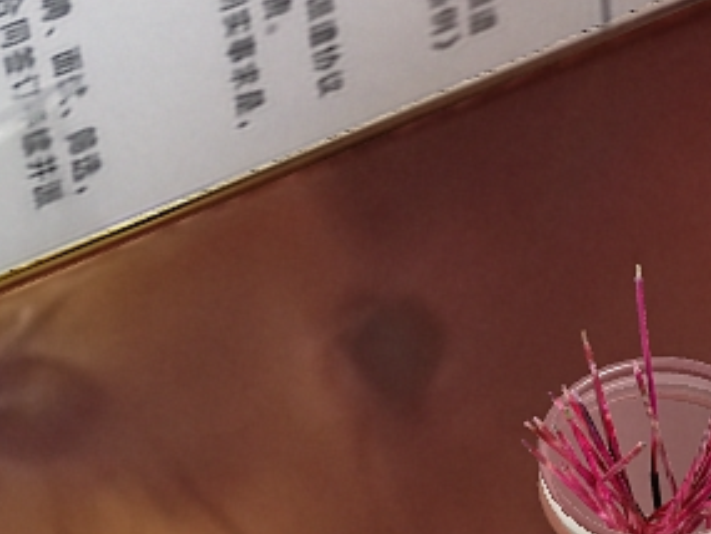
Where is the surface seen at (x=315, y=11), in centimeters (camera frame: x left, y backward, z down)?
(1.2, -105.4, -8.0)

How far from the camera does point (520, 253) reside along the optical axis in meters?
1.064

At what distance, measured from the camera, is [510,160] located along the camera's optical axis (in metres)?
1.091

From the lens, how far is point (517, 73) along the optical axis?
1.114 m

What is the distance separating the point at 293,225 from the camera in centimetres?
107.9

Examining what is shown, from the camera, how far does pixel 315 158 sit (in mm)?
1095

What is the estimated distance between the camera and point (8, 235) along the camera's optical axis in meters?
1.053

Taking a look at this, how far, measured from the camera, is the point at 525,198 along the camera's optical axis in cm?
108.0

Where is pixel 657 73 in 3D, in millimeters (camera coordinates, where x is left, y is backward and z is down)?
(-100, -1114, -64)

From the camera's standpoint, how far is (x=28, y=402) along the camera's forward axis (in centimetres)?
103.7
